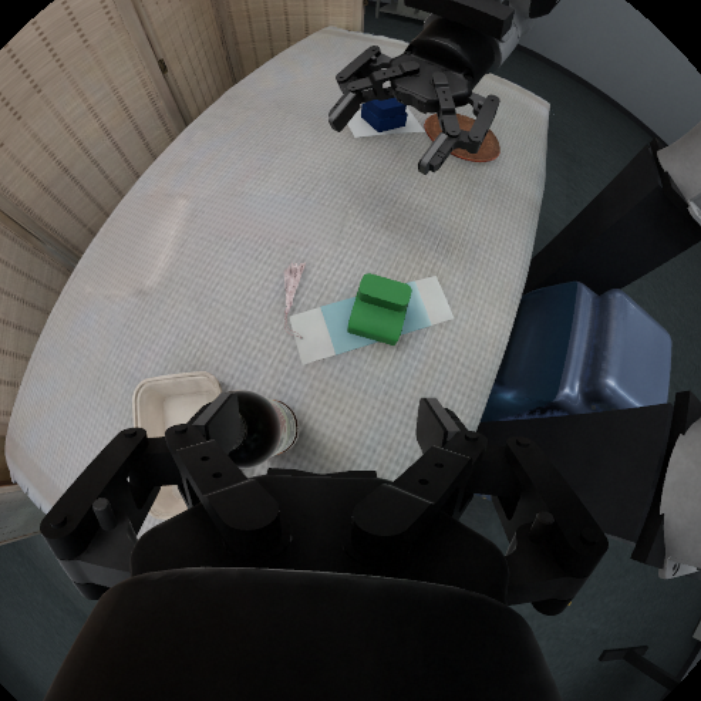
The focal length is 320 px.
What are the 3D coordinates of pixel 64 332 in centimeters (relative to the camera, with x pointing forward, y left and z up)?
(39.5, 49.0, 4.0)

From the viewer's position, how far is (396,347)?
40.8cm

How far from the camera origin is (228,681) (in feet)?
0.041

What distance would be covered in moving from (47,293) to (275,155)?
712mm

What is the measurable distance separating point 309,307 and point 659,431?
438 mm

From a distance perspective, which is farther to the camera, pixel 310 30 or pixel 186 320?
pixel 310 30

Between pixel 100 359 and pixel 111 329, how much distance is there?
1.97 inches

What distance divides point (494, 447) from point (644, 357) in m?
0.544

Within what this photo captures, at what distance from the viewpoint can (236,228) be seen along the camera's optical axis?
44.3 cm

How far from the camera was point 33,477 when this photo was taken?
331 millimetres

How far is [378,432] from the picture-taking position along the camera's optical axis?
38.1 centimetres

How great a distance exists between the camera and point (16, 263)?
0.454 m

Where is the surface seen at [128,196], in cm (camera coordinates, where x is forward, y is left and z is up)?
(46.1, 41.9, 30.2)

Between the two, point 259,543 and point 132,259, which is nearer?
point 259,543

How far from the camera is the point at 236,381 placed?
389 millimetres

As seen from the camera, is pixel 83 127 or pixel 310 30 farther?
pixel 310 30

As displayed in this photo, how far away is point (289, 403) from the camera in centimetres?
38.6
